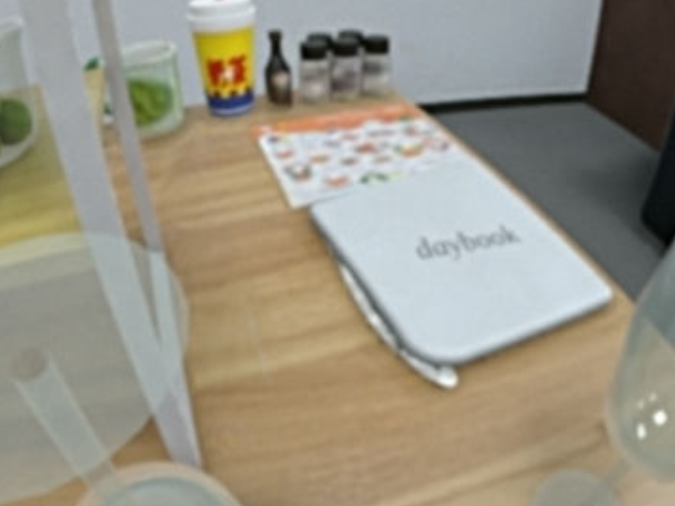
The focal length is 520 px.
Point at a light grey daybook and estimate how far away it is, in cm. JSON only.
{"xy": [485, 271], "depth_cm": 36.6}
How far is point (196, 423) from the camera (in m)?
0.304
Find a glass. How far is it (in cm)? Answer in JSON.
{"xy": [666, 415], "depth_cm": 13.0}
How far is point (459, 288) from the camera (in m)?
0.354
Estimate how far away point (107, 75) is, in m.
0.321
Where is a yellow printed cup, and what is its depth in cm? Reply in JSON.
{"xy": [231, 75], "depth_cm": 59.2}
